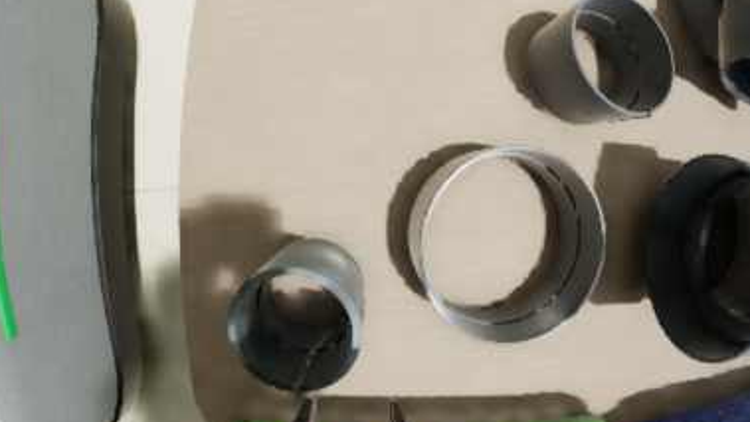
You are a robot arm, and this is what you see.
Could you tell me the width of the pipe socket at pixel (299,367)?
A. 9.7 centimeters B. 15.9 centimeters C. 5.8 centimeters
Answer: C.
